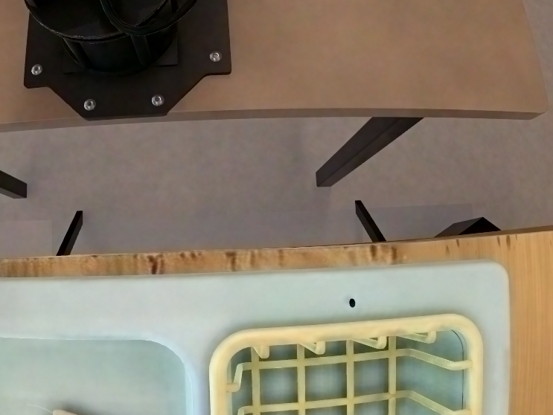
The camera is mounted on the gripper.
Measure the straight-line distance from the yellow dish rack located at [436, 321] to the point at [345, 157]. Answer in centimeters.

64.8 centimeters.

Which one is closer up, the yellow dish rack located at [436, 321] or the point at [123, 97]?

The yellow dish rack located at [436, 321].

Which is the more distant of the point at [318, 408] and the point at [328, 111]?

The point at [328, 111].

